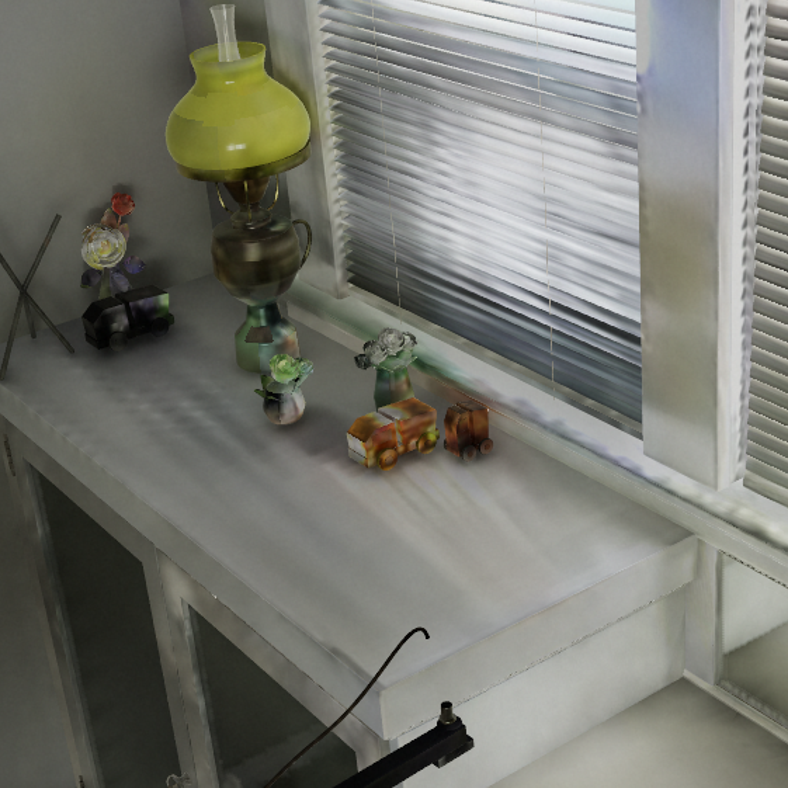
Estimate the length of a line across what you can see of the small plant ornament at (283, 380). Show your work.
True span: about 9.4 cm
Edge pixels: (273, 423), (289, 356)
Span in the image = sqrt((289 - 273)^2 + (423 - 356)^2) = 69 px
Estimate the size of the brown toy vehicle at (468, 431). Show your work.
True span: about 7.9 cm
Edge pixels: (468, 400), (468, 461)
Span in the image = 461 - 400 = 61 px
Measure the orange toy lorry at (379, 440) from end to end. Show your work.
True span: about 12.4 cm
Edge pixels: (348, 454), (436, 416)
Span in the image = sqrt((436 - 348)^2 + (454 - 416)^2) = 96 px
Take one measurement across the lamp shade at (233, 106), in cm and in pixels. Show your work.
True span: about 17.6 cm
Edge pixels: (175, 106), (304, 106)
Span in the image = 304 - 175 = 129 px
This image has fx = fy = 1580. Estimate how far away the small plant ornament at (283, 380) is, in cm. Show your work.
Distance from the camera = focal length * true span / span in the image = 1580 * 9.4 / 69 = 215.2 cm
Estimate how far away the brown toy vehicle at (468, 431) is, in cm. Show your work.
Distance from the camera = focal length * true span / span in the image = 1580 * 7.9 / 61 = 204.6 cm
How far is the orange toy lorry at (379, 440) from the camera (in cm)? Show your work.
Distance from the camera = focal length * true span / span in the image = 1580 * 12.4 / 96 = 204.1 cm
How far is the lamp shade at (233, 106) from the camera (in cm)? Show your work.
Distance from the camera = focal length * true span / span in the image = 1580 * 17.6 / 129 = 215.6 cm
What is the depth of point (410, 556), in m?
1.836
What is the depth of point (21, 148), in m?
2.432
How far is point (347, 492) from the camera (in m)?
1.985
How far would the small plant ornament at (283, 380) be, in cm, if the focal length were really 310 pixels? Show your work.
Distance from the camera = focal length * true span / span in the image = 310 * 9.4 / 69 = 42.2 cm
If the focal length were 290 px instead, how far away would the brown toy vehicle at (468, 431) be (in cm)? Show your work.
Distance from the camera = focal length * true span / span in the image = 290 * 7.9 / 61 = 37.6 cm
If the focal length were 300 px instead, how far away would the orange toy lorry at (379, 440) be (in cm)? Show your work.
Distance from the camera = focal length * true span / span in the image = 300 * 12.4 / 96 = 38.8 cm
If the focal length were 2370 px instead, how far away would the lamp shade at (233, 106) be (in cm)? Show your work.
Distance from the camera = focal length * true span / span in the image = 2370 * 17.6 / 129 = 323.3 cm
